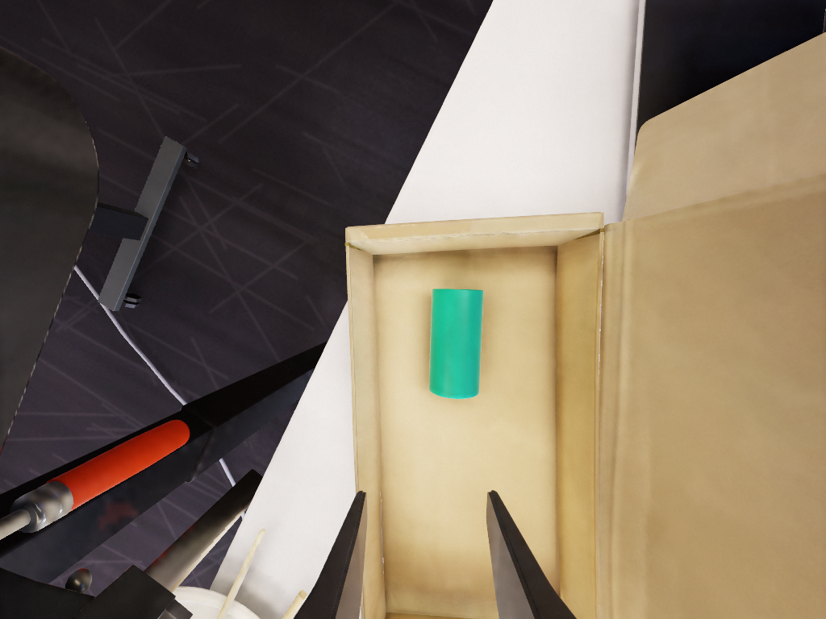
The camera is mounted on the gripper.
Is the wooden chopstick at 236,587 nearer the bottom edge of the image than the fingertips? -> Yes.
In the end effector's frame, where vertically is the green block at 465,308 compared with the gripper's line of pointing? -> Up: 5.4cm.
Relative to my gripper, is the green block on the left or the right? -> Right.
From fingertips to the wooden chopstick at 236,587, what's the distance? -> Approx. 18.9cm.
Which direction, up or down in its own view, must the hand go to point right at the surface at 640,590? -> Down.
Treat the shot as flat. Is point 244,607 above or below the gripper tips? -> Below.
